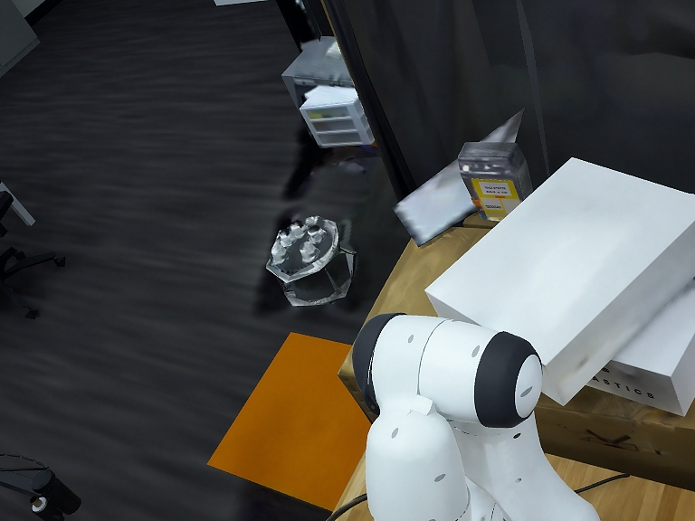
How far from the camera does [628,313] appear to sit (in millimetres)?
1298

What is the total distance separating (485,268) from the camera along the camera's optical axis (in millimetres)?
1454

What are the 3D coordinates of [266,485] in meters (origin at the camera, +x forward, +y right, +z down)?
(2.576, -0.270, 0.749)

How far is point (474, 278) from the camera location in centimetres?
144.8

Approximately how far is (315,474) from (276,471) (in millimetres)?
149

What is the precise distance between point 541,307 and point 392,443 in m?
0.608

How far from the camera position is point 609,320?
1278 millimetres

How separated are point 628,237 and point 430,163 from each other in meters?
1.136

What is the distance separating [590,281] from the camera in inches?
51.67

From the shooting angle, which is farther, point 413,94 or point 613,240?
point 413,94

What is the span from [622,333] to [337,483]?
1.401m

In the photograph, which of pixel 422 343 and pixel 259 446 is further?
pixel 259 446

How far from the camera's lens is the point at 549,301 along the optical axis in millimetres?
1322

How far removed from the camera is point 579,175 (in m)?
1.520

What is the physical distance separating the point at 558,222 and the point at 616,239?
0.416 feet

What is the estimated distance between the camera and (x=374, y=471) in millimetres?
814

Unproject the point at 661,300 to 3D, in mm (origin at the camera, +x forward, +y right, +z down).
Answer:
(1335, 542, 70)

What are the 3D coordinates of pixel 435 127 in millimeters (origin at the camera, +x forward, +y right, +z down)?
(2381, 272, -411)

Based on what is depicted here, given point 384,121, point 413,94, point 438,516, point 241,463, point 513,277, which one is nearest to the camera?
point 438,516

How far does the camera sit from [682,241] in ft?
4.289

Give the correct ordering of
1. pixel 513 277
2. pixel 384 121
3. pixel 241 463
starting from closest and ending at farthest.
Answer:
pixel 513 277, pixel 384 121, pixel 241 463

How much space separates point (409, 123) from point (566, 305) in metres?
1.137

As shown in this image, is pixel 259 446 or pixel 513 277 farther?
pixel 259 446
